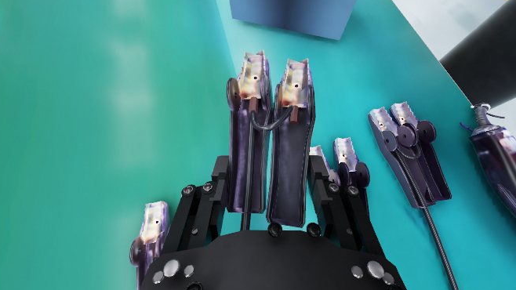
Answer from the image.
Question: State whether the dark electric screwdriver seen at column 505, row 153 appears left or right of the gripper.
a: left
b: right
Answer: b: right

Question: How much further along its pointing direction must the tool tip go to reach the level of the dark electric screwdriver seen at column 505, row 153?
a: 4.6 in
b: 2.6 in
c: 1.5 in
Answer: b: 2.6 in

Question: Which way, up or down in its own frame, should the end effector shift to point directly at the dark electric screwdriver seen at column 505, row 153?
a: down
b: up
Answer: a: down

